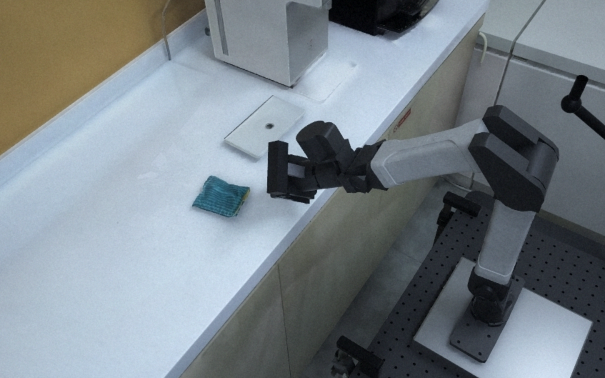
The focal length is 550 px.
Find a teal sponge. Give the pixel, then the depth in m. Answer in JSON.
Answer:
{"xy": [232, 196], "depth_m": 1.108}

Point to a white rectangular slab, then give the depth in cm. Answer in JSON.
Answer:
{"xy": [259, 132], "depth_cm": 122.9}

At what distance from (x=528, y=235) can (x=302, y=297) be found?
0.549 meters

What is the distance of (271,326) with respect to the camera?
1.273m

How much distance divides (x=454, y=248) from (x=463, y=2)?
0.787 metres

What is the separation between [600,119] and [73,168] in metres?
1.499

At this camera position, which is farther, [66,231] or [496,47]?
[496,47]

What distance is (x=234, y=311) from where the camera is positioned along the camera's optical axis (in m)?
1.061

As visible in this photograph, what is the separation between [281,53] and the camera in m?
1.277

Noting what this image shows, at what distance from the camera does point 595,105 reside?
5.457 ft

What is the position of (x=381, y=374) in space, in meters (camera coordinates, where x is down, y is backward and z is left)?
(0.338, -1.008, -0.143)

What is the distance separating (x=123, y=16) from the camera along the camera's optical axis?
129.7cm

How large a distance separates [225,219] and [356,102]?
0.449 metres

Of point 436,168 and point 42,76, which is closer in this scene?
point 436,168

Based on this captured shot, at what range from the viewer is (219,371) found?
112.5cm

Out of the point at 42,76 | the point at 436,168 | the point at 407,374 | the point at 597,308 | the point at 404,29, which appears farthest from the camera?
the point at 404,29

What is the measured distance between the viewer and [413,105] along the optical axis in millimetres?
1473

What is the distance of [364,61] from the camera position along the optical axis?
4.673ft

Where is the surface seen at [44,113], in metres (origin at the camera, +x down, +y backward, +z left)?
(-0.172, -1.225, 0.587)
